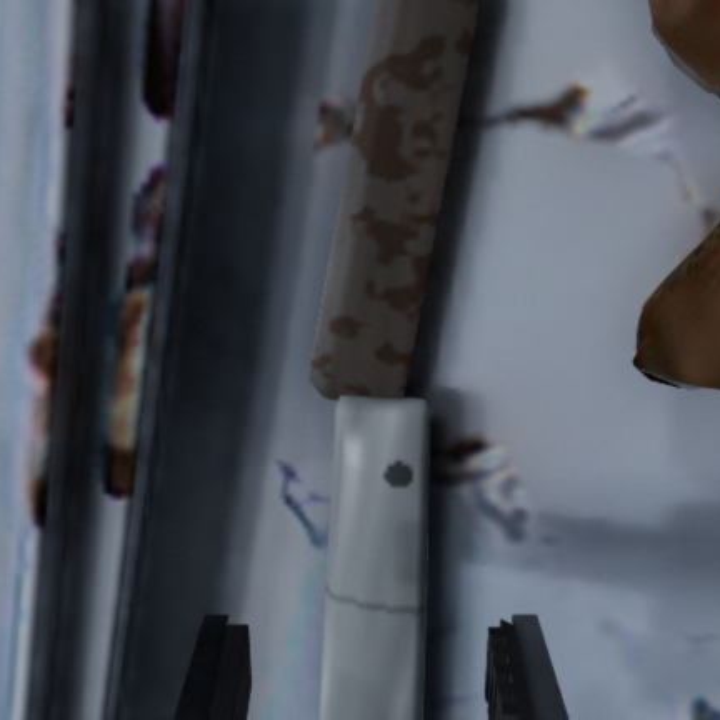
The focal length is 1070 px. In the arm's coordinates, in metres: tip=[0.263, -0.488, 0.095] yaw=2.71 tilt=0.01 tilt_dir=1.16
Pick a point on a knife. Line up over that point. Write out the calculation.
Knife: at (387, 584)
Going straight down, the gripper lands at: (370, 526)
Gap right in the image ≈ 0.003 m
Gap up in the image ≈ -0.012 m
Image right, in the arm's axes = (cos(yaw), sin(yaw)) = (cos(2.71), sin(2.71)) = (-0.908, 0.418)
Image up, in the arm's axes = (-sin(yaw), cos(yaw)) = (-0.418, -0.908)
Move = gap right · image right + gap up · image up = 0.003 · (-0.908, 0.418) + (-0.012) · (-0.418, -0.908) = (0.002, 0.012) m
Target = tip + move = (0.263, -0.488) + (0.002, 0.012) = (0.265, -0.476) m
Distance to move = √(0.002² + 0.012²) = 0.012 m
Lined up to begin with (within 0.02 m)? 0.012 < 0.02, so yes
